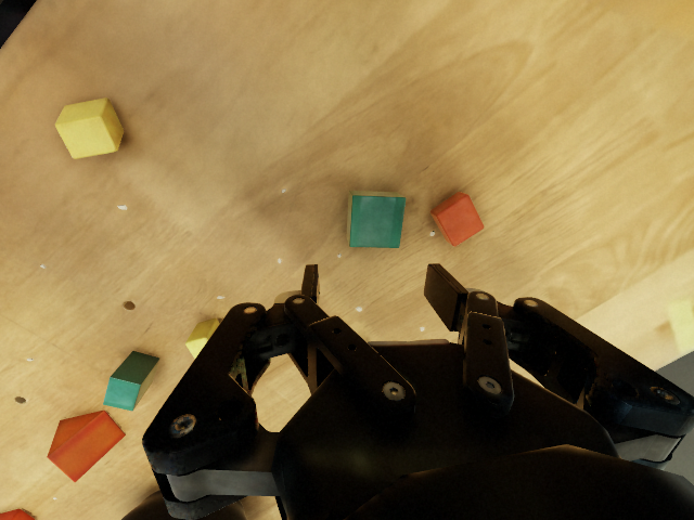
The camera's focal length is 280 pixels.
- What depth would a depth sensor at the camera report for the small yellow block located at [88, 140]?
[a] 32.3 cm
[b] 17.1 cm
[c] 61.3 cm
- [b]
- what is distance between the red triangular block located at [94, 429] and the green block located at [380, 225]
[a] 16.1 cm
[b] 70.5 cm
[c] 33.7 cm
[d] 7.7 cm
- [c]
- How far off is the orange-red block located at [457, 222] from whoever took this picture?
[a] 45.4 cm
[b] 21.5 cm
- [b]
